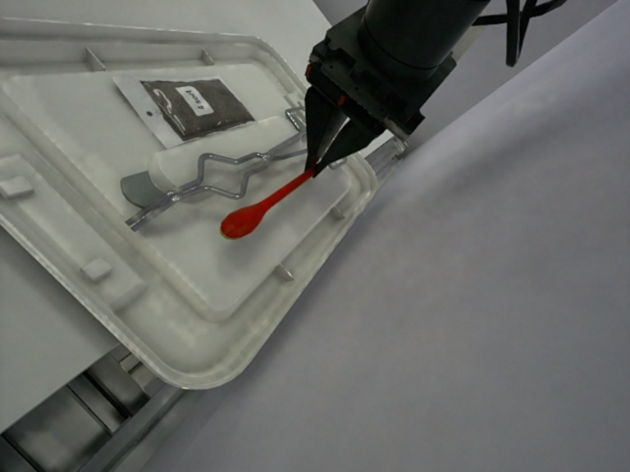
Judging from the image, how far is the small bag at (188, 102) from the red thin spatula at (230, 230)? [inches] Straight line: 4.5 inches.
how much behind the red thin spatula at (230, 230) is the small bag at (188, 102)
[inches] Approximately 1.9 inches.
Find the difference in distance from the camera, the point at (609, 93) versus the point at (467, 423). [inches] The point at (609, 93) is farther by 3.6 inches.
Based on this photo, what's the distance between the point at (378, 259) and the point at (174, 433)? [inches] Looks like 6.0 inches.
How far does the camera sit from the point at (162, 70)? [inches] Somewhere near 8.2 inches.
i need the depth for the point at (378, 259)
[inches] Roughly 6.7 inches from the viewpoint.
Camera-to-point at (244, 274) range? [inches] Maybe 6.9 inches.
